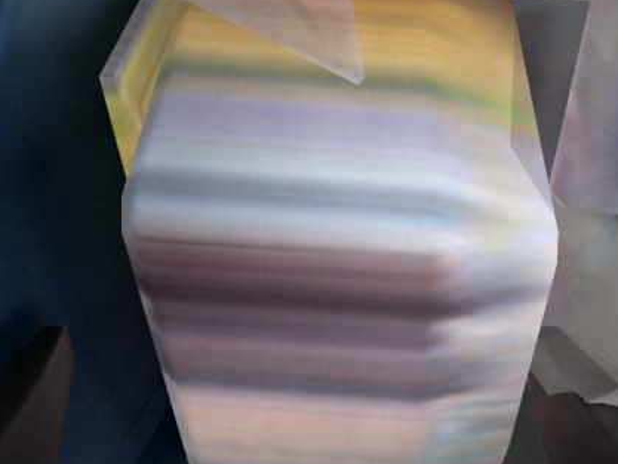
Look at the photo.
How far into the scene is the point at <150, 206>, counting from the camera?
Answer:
8.5 cm
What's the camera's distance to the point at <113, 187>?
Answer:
15.5 cm
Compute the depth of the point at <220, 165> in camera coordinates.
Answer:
8.9 cm
